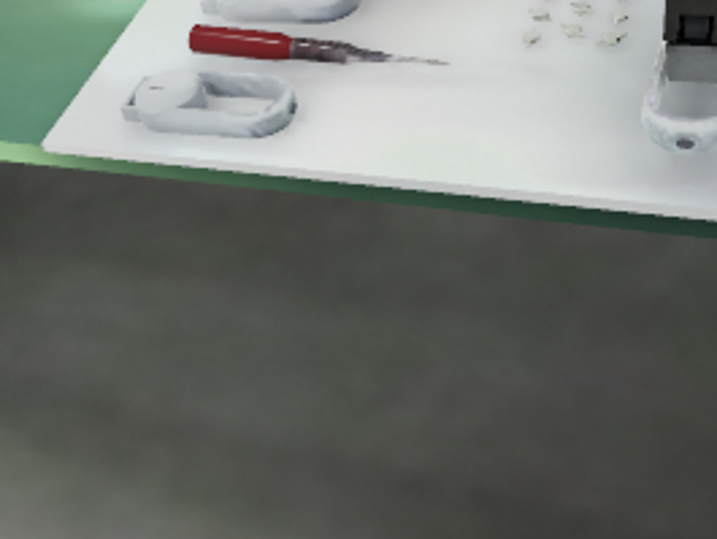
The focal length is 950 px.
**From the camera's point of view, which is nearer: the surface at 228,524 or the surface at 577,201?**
surface at 577,201

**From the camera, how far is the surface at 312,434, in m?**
1.5

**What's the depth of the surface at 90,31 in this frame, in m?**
1.0

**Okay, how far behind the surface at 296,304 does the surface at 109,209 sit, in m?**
0.3

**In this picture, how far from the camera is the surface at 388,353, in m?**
1.6

